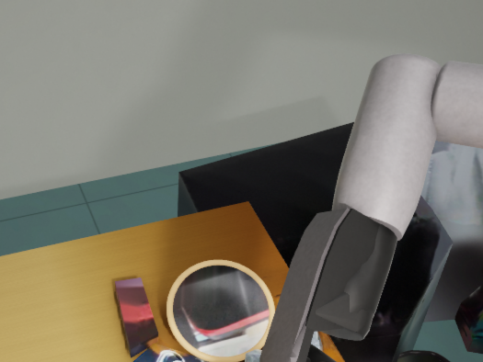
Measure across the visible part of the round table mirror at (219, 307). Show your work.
Actual size: about 16.0 cm
Edges: (203, 359), (235, 262)
Size in the image = sqrt((235 - 203)^2 + (359 - 262)^2) = 102 px
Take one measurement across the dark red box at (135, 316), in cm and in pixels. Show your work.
Actual size: about 4.5 cm
Edges: (122, 319), (151, 313)
Size in the image = sqrt((151 - 122)^2 + (319 - 313)^2) = 30 px
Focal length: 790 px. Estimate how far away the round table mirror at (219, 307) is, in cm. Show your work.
Distance from the camera = focal length * actual size / size in the image = 790 * 16.0 / 102 = 123.9 cm
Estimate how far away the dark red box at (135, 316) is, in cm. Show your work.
Distance from the camera = focal length * actual size / size in the image = 790 * 4.5 / 30 = 118.5 cm
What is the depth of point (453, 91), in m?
0.796
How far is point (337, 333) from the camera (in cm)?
80.1
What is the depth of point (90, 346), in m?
1.162
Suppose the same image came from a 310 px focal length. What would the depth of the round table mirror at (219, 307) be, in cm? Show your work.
Distance from the camera = focal length * actual size / size in the image = 310 * 16.0 / 102 = 48.6 cm
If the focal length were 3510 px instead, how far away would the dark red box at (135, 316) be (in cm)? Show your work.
Distance from the camera = focal length * actual size / size in the image = 3510 * 4.5 / 30 = 526.5 cm
